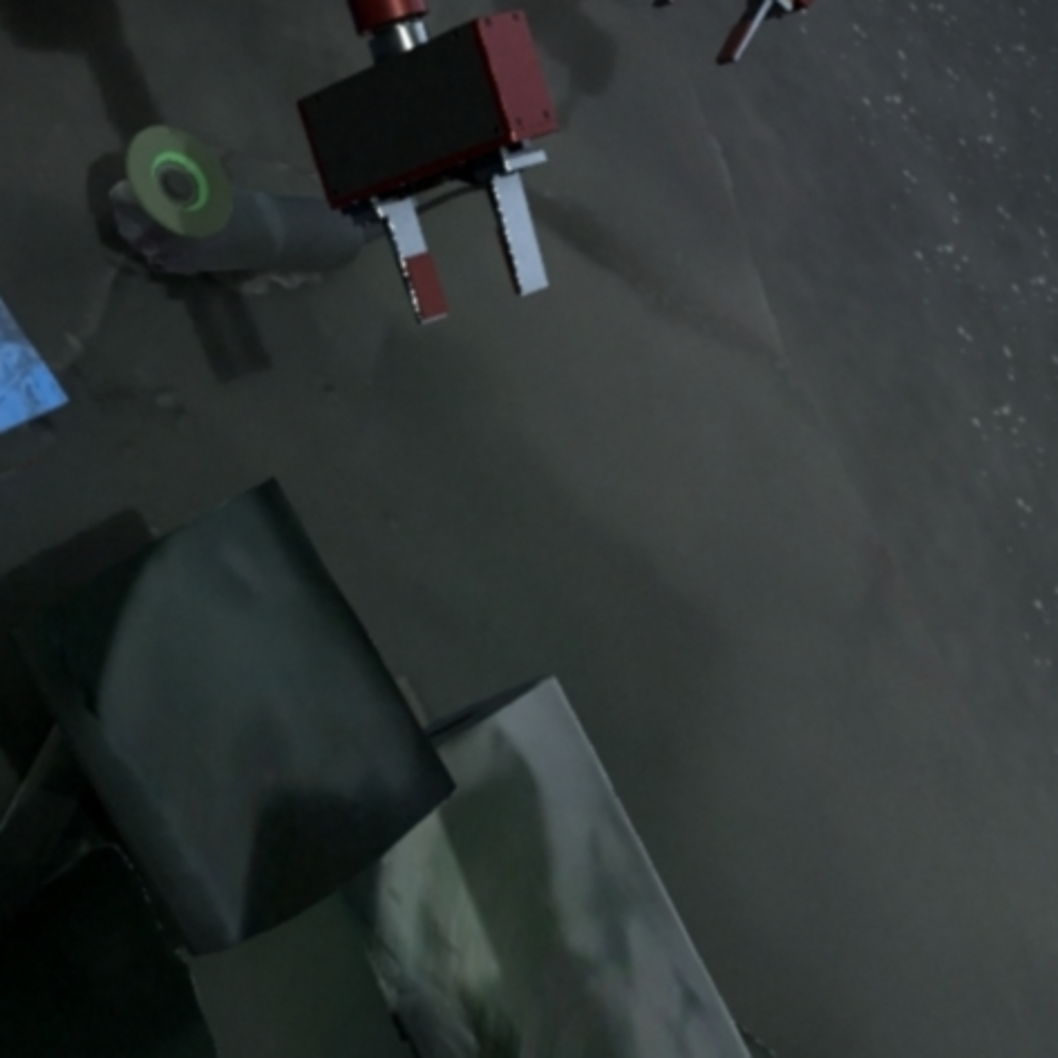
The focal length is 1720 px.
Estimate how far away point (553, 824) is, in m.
1.100
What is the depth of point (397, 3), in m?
1.022
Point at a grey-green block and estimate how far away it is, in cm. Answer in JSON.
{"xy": [265, 678], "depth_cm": 100.2}
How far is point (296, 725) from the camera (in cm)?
100.2
